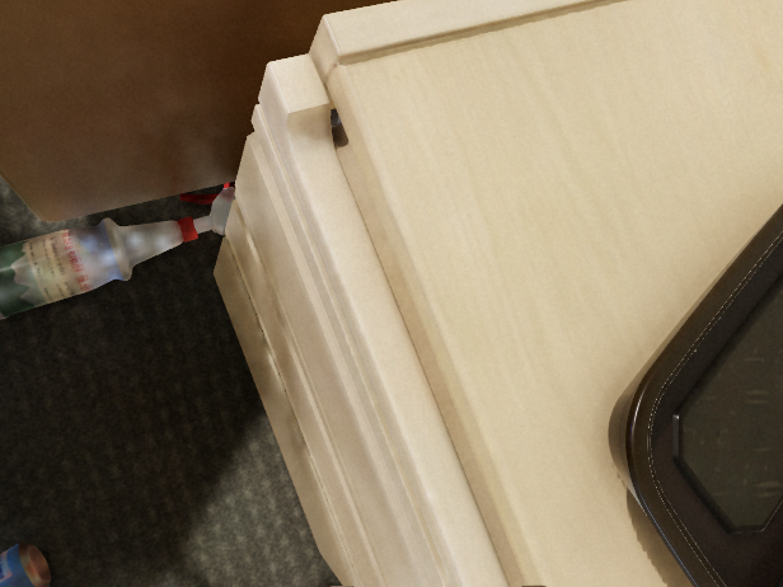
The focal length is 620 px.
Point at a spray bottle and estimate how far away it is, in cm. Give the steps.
Pixel: (14, 264)
Opposite edges: (101, 220), (118, 279)
Size in pixels = sqrt((118 - 101)^2 + (279 - 220)^2) = 61 px
Actual size: about 7.8 cm
Depth = focal length * actual size / size in pixels = 620 * 7.8 / 61 = 79.3 cm
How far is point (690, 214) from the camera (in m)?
0.287
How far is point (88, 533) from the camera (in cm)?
77.9
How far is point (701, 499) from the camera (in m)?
0.256
